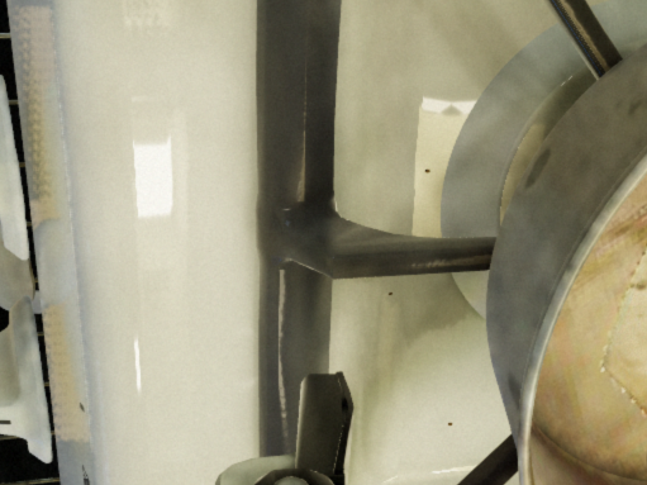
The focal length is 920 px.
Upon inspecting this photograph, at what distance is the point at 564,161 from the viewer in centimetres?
19.4

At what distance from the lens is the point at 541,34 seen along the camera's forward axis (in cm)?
25.5

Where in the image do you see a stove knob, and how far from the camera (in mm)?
(9, 391), 297 mm

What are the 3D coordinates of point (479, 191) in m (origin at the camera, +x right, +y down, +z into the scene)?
(0.045, -0.014, 0.264)

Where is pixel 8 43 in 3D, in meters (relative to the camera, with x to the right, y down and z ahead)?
(-0.235, -0.148, 0.683)

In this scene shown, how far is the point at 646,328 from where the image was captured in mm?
242

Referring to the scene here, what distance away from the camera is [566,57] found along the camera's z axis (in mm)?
254

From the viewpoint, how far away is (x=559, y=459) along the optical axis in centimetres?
24.6

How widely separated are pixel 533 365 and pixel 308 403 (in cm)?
4.5

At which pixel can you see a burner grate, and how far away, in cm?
[293, 162], 22.9 cm

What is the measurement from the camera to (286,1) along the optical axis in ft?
0.704

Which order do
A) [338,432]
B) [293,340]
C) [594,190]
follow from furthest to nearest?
[293,340], [594,190], [338,432]

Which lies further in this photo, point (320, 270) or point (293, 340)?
point (293, 340)

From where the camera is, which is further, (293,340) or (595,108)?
(293,340)

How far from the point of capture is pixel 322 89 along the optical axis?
227 mm

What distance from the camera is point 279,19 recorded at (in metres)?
0.216

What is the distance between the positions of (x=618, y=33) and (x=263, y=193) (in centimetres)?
10.8

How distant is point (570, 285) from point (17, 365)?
0.643ft

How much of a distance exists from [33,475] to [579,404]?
0.669 meters
